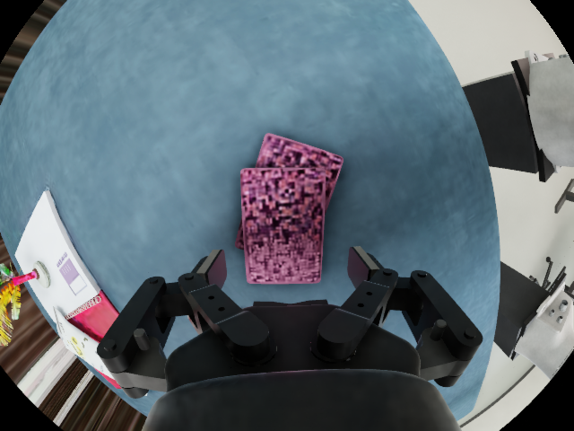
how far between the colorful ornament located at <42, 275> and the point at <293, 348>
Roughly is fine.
The distance from the colorful ornament located at <42, 275> to the point at <293, 348> is 36 cm.
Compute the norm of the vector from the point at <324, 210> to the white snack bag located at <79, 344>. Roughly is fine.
The white snack bag located at <79, 344> lies at a distance from the point at <324, 210> of about 39 cm.
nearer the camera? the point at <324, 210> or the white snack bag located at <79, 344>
When the point at <324, 210> and the white snack bag located at <79, 344> are compared by distance to the camera, the closer is the point at <324, 210>.
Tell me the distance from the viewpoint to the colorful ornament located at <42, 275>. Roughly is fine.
The colorful ornament located at <42, 275> lies at roughly 17 cm from the camera.
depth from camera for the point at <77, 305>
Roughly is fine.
The point at <77, 305> appears at a camera distance of 19 cm.
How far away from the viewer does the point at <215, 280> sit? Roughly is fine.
The distance from the camera to the point at <215, 280> comes out to 12 cm.
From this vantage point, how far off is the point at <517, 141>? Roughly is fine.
The estimated depth of the point at <517, 141> from the camera is 18 cm.
